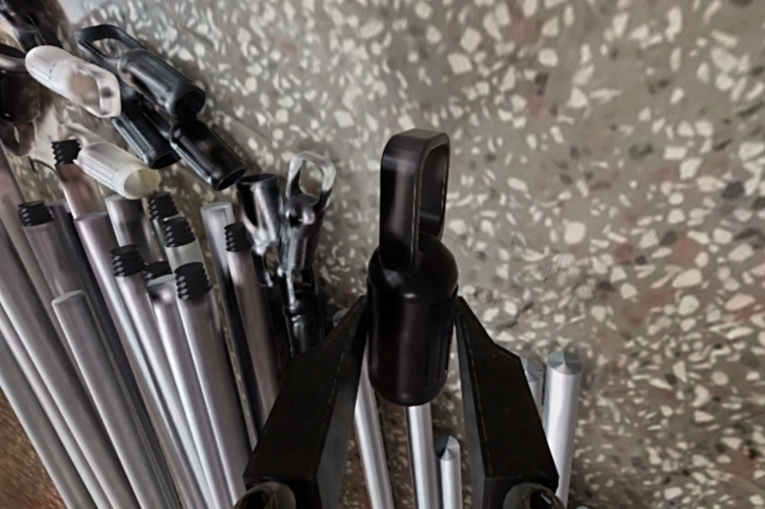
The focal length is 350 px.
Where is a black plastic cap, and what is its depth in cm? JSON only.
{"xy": [415, 290], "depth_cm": 9.4}
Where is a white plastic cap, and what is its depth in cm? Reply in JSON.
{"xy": [79, 76], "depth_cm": 22.8}
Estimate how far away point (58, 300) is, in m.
0.295
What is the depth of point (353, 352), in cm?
8.9
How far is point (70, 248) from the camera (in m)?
0.318
